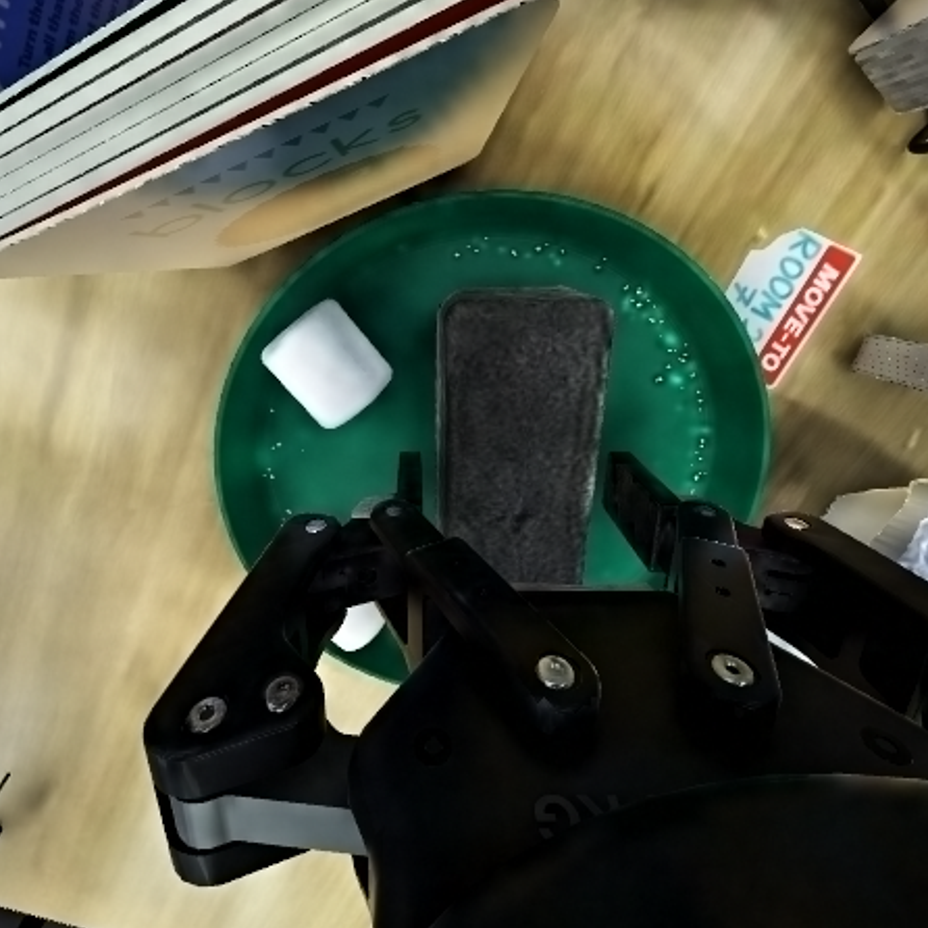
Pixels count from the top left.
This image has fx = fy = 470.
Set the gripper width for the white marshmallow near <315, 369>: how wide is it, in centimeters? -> 2.8 cm
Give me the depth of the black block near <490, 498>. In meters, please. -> 0.146 m
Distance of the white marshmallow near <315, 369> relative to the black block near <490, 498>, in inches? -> 2.6 in
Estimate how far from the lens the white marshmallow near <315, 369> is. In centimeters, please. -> 13.5 cm
